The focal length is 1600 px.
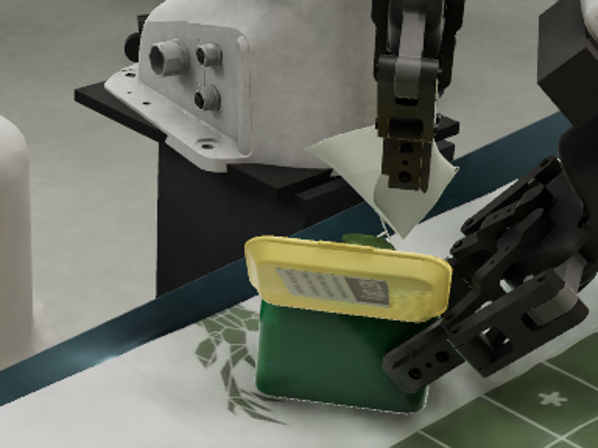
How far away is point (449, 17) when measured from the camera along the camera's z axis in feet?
2.225

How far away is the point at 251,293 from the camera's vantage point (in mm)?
865

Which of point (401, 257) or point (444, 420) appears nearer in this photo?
point (401, 257)

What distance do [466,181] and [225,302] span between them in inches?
8.84

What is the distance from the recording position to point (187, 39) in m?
1.034

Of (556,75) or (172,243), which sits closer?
(556,75)

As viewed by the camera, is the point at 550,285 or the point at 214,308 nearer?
the point at 550,285

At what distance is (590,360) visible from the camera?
820 mm

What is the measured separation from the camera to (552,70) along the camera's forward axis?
0.656 m

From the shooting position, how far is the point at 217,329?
0.827 meters

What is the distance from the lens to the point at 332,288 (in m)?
0.697

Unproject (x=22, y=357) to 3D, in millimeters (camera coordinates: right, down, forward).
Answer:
(-182, 87, 1046)

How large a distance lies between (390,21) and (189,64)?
1.287ft

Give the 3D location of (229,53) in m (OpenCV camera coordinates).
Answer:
(-0.043, -0.106, 0.995)

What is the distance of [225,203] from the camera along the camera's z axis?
1035mm

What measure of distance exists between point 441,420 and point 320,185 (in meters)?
0.268

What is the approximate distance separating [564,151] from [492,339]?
0.090m
